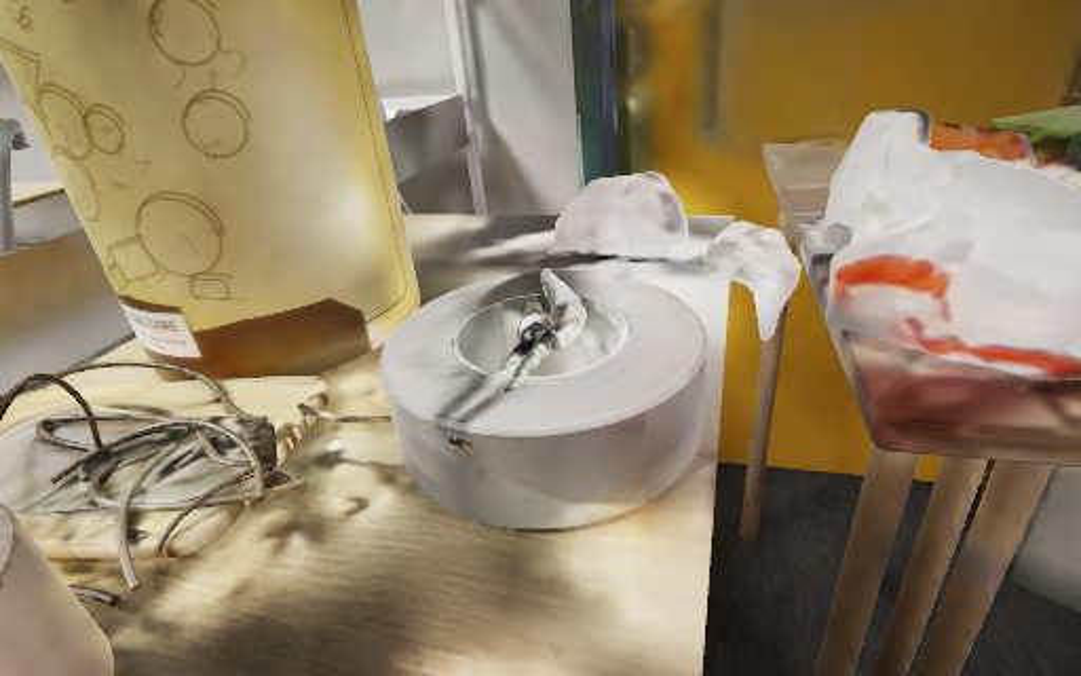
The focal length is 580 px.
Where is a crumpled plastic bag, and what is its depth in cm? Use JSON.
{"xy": [987, 233], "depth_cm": 35.6}
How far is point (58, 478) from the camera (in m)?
0.248
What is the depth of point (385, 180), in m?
0.352
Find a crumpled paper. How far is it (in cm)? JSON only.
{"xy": [600, 231], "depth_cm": 43.3}
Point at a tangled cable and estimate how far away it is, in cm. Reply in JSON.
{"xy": [47, 438], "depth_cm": 27.7}
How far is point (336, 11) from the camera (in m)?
0.298
